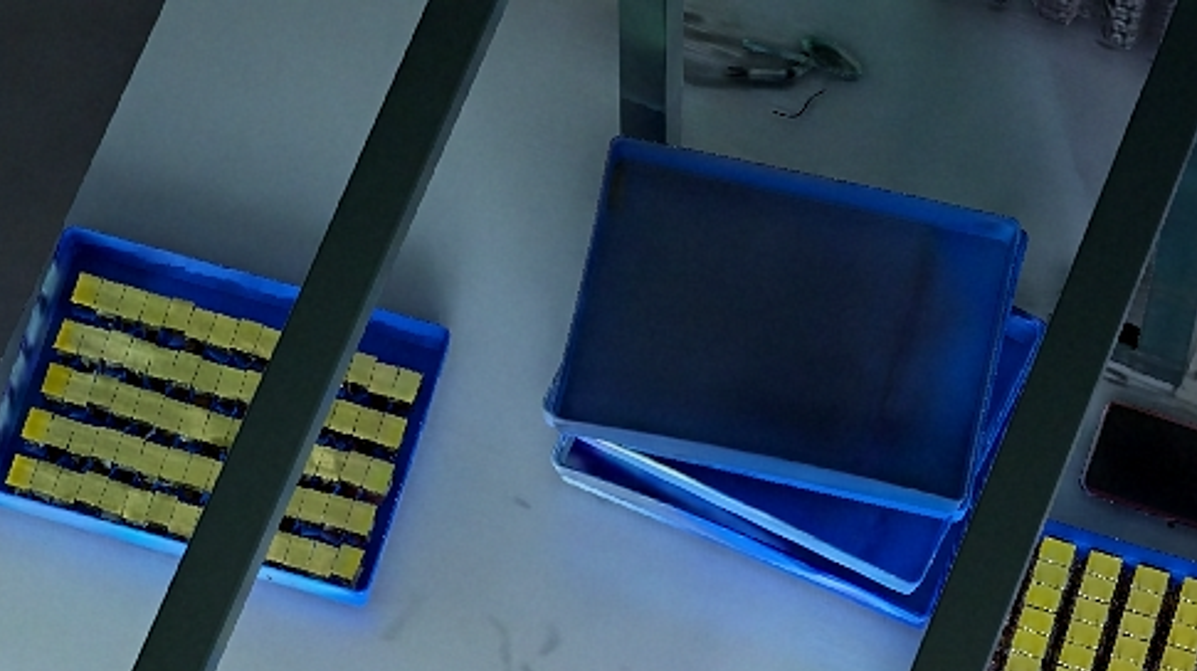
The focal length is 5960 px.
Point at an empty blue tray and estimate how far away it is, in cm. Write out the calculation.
Location: (679, 267)
Edge pixels: (580, 280), (991, 366)
Size in the image = √((991 − 580)² + (366 − 280)²) = 420 px
Physical size ≈ 31.3 cm
Depth = focal length × physical size / size in the image = 5960 × 31.3 / 420 = 444.2 cm
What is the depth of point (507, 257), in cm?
464.9
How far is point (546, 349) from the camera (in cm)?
462.4
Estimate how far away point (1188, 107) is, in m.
3.554
